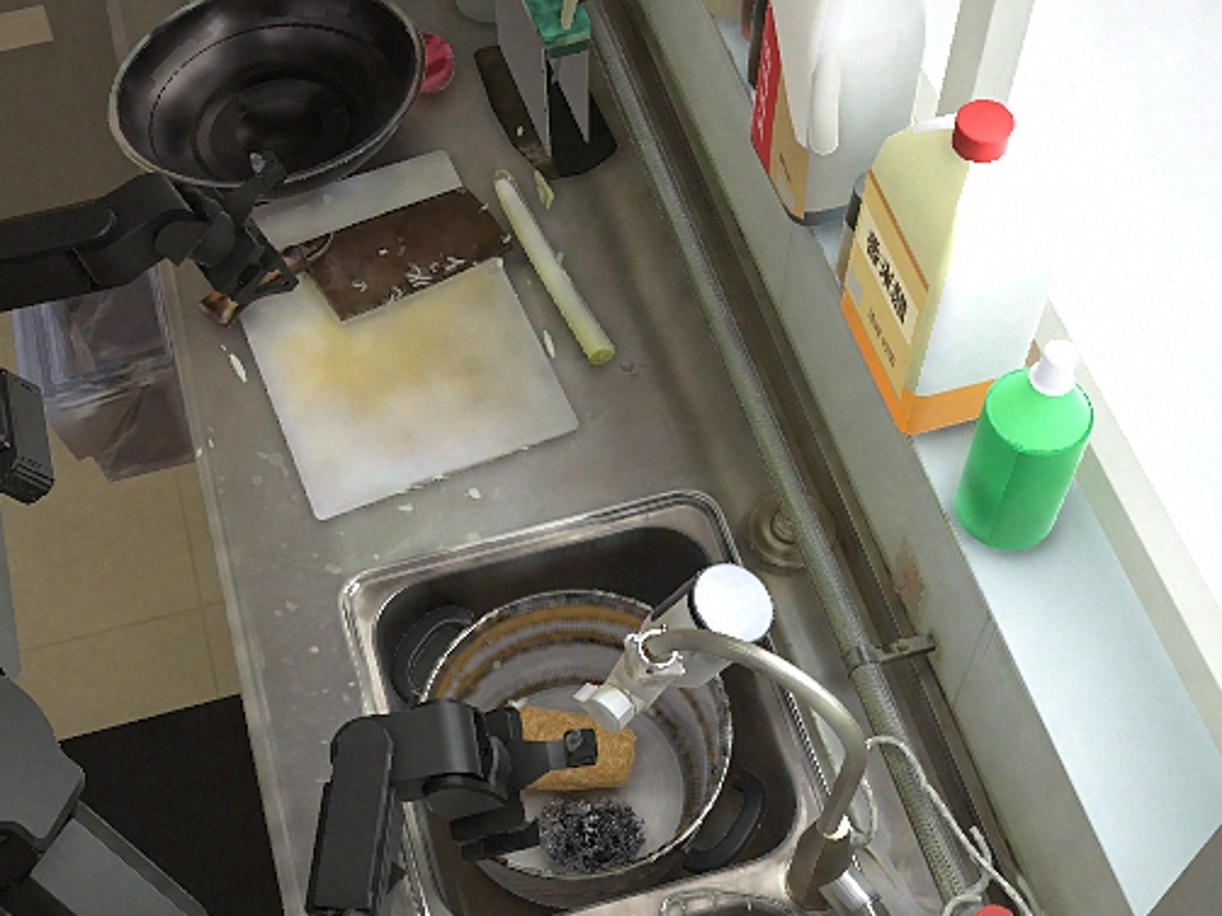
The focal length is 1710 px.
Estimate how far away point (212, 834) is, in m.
2.099
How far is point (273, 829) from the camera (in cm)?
149.8
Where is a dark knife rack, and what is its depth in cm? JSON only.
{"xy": [513, 98], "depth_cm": 194.0}
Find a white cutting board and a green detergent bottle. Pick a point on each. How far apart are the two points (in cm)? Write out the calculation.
White cutting board: at (368, 411), depth ≈ 172.5 cm
Green detergent bottle: at (1014, 499), depth ≈ 128.5 cm
Difference across the image ≈ 53.5 cm
Depth difference = 172.5 - 128.5 = 44.0 cm
Straight-line distance = √(difference across the image² + depth difference²) = √(53.5² + 44.0²) = 69.3 cm
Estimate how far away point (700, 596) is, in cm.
126.3
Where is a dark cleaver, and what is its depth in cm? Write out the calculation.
Location: (414, 234)
Edges: (314, 284), (495, 220)
Apparent span = √((495 - 314)² + (284 - 220)²) = 192 px
Actual span ≈ 20.8 cm
Depth = focal length × actual span / apparent span = 1710 × 20.8 / 192 = 185.2 cm
